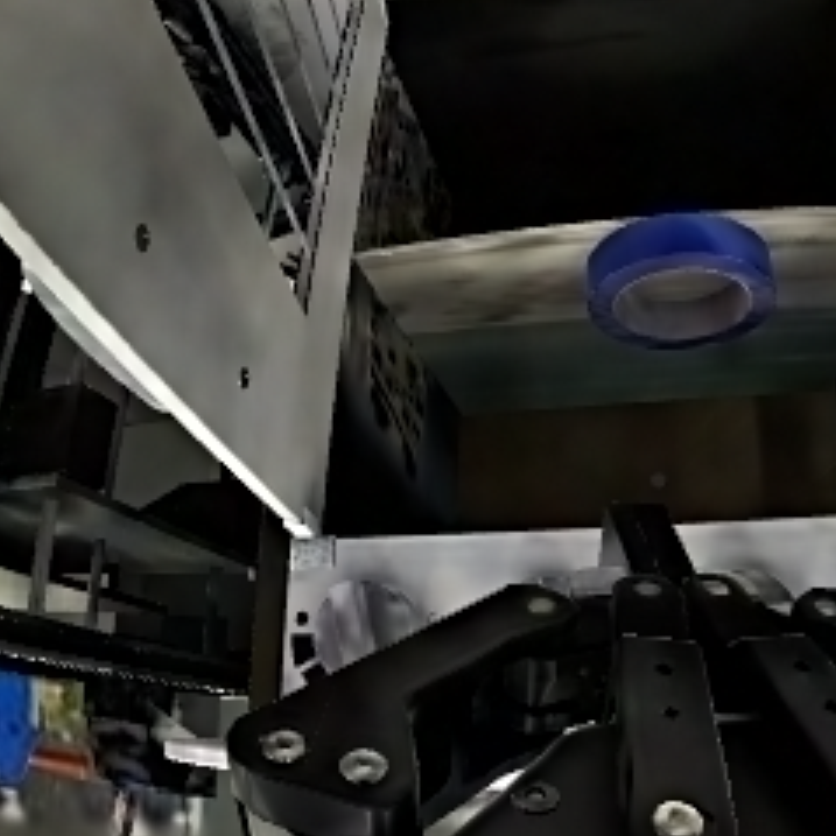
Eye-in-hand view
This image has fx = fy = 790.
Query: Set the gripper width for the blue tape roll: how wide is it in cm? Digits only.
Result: 9.5
